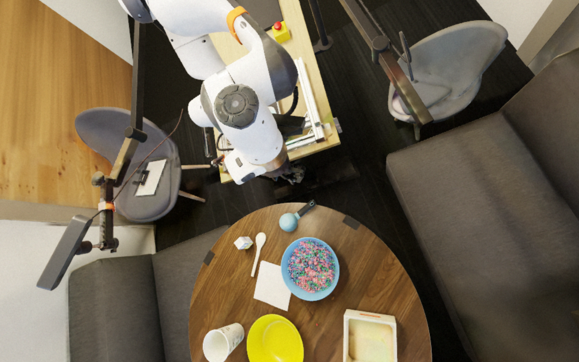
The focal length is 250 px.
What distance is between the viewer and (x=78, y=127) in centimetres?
179.9

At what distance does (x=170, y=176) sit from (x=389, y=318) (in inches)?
66.76

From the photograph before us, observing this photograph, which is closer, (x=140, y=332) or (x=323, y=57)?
(x=140, y=332)

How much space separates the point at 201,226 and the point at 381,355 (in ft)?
6.020

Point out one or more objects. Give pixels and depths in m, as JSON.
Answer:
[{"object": "white board", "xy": [152, 173], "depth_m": 1.875}, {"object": "white paper napkin", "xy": [273, 284], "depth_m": 0.821}, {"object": "yellow bowl", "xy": [269, 338], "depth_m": 0.790}, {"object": "blue bowl", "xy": [285, 266], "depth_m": 0.769}, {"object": "blue utensil", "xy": [289, 225], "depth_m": 0.813}]

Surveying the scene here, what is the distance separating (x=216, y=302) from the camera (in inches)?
34.64

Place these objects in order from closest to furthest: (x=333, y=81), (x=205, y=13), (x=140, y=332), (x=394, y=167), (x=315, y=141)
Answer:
(x=205, y=13), (x=315, y=141), (x=394, y=167), (x=140, y=332), (x=333, y=81)

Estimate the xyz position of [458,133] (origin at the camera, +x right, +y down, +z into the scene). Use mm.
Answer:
(892, -252, 1313)

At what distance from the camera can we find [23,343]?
1337mm

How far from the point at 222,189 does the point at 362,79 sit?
1.481m

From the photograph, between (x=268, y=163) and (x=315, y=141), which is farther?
(x=315, y=141)

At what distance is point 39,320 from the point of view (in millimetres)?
1427

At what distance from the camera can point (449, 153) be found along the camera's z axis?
1.303 meters

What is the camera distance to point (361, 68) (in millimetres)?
2020

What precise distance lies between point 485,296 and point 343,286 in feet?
2.744

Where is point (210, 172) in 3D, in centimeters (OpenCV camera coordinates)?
(-72.2, -7.7, 230.3)

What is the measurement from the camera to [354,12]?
544 mm

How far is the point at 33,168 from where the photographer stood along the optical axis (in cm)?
168.5
